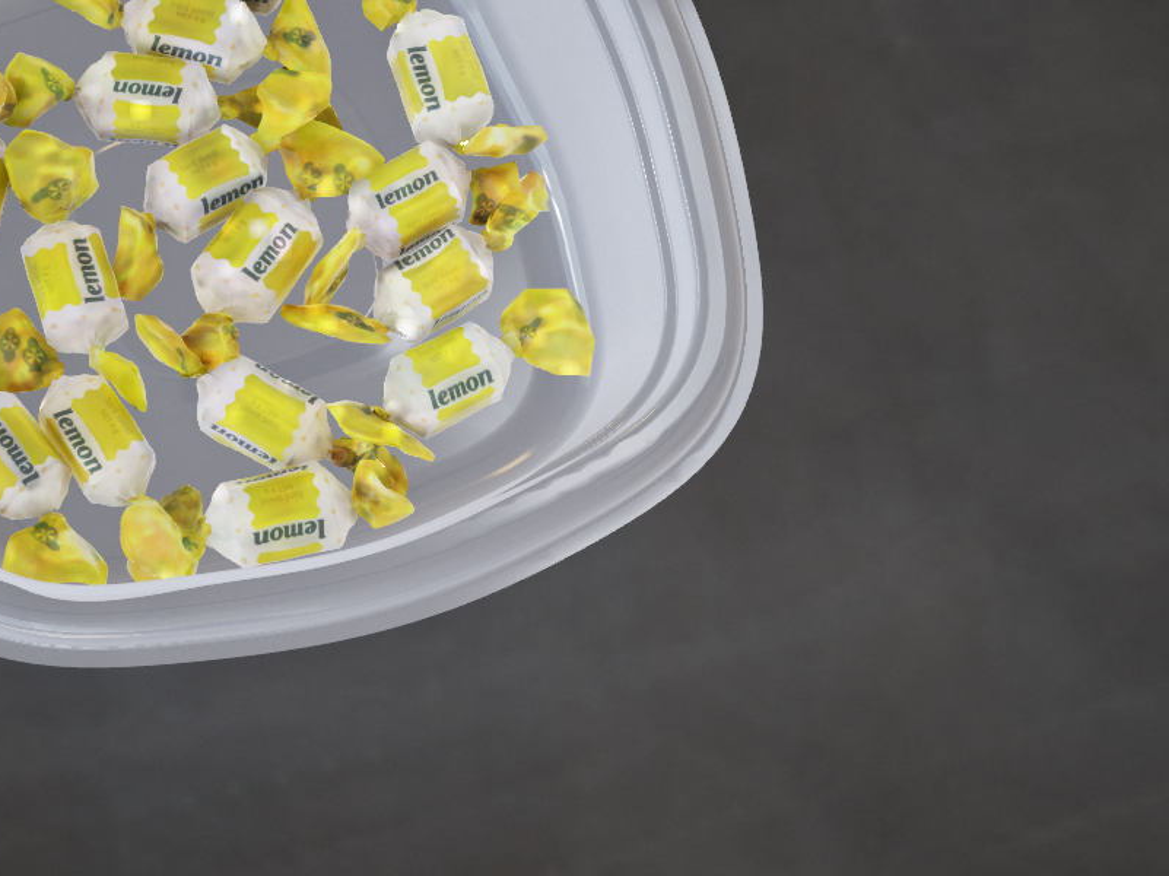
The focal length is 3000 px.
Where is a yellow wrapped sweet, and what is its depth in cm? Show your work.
Position in the image: (270, 526)
Endpoints: (180, 532), (396, 493)
Size in the image = √((396 - 180)² + (532 - 493)²) = 219 px
Real size ≈ 4.0 cm
Distance = focal length × real size / size in the image = 3000 × 4.0 / 219 = 54.8 cm
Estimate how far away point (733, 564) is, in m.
0.563
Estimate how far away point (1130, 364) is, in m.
0.584
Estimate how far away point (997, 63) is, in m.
0.600
